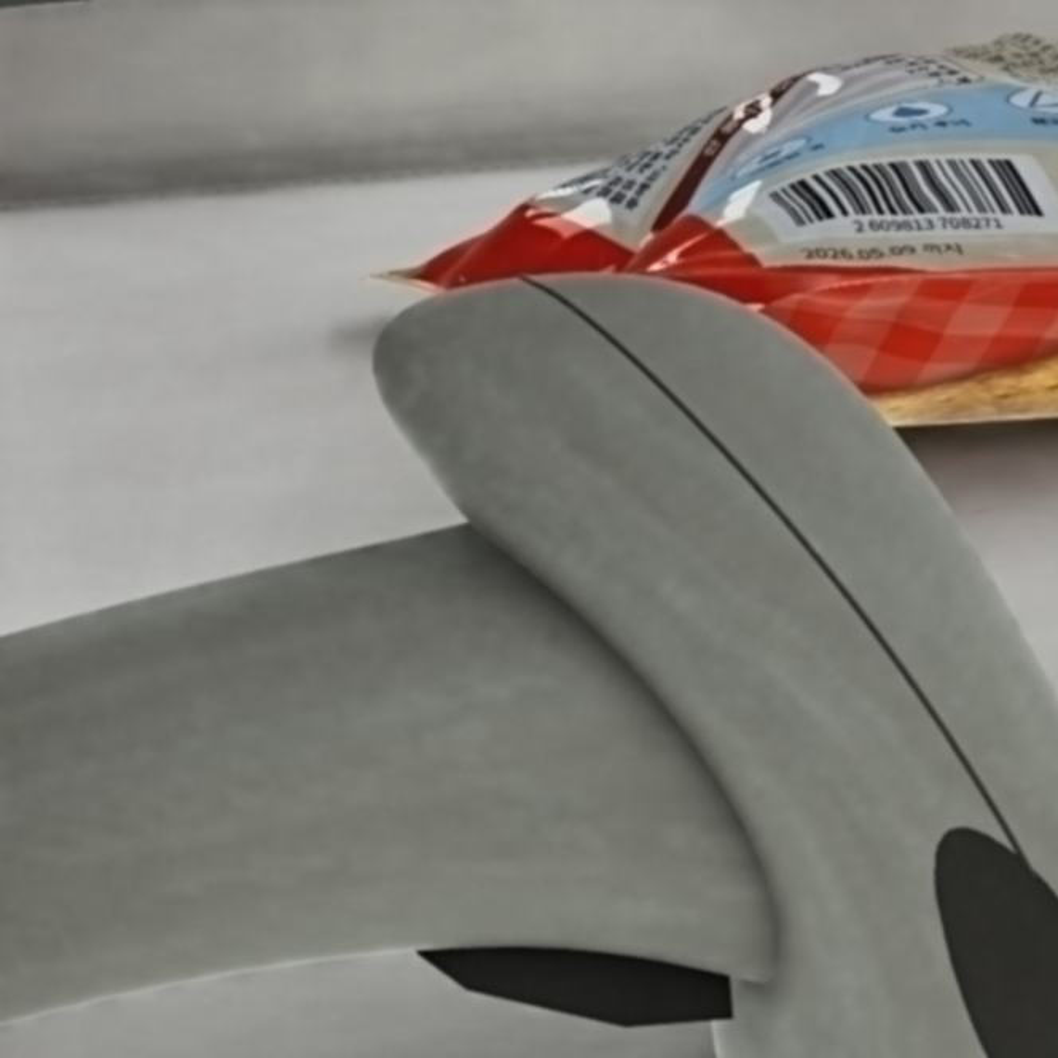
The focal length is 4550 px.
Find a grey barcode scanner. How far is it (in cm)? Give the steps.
Position in the image: (684, 636)
Endpoints: (620, 1025), (764, 315)
Size in pixels = √((764 - 620)² + (1025 - 315)²) = 724 px
Physical size ≈ 6.5 cm
Distance from the camera = focal length × physical size / size in pixels = 4550 × 6.5 / 724 = 40.8 cm
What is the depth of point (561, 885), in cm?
39.1
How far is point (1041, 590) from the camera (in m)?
0.614
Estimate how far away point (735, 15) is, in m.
1.021
